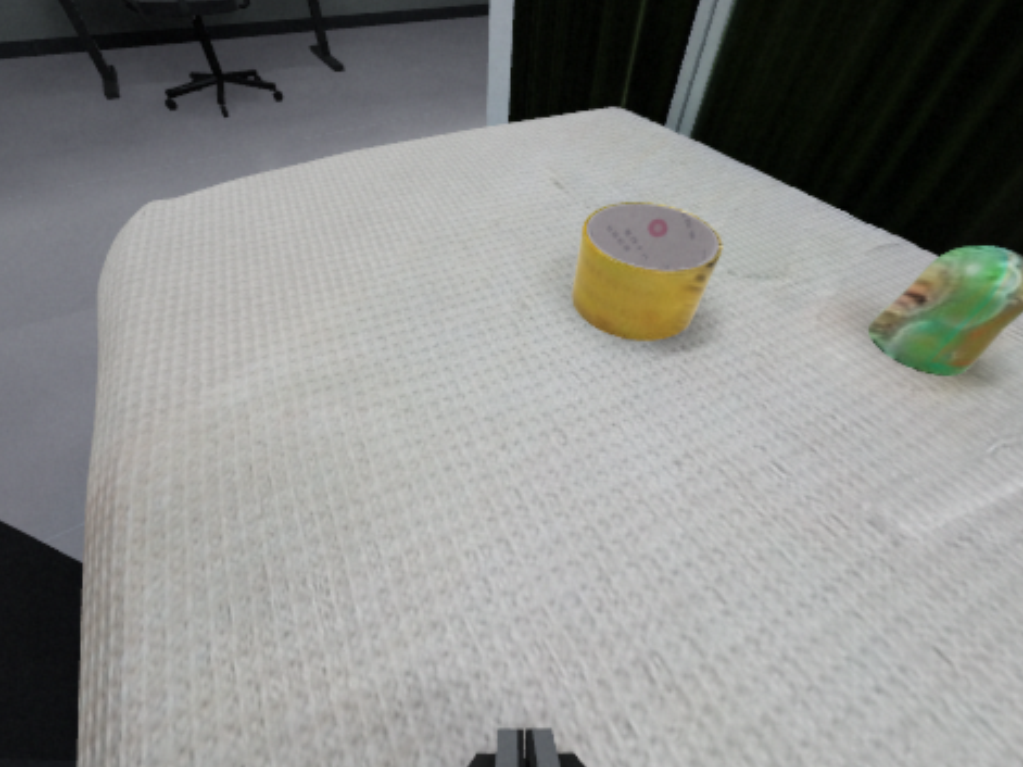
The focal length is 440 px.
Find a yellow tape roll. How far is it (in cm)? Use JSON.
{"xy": [663, 257], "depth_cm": 32.2}
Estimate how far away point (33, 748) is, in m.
0.26
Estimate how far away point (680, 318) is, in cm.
28.1
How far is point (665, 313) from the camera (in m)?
0.27
